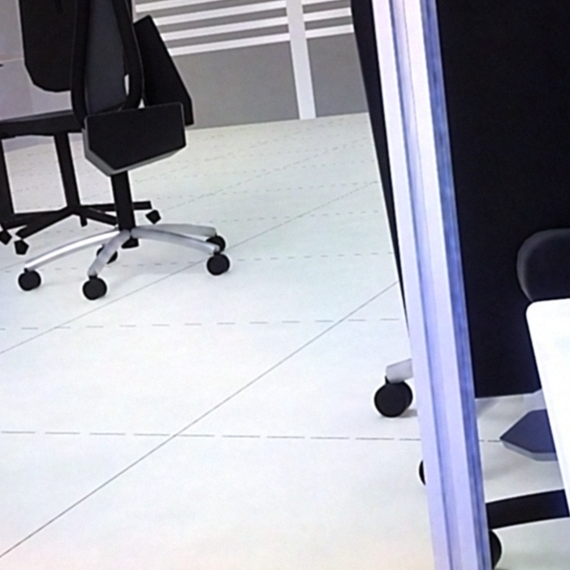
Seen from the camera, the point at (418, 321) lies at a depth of 795 millimeters.
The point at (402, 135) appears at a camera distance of 772 millimeters.
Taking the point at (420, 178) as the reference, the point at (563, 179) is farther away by 305 millimeters.
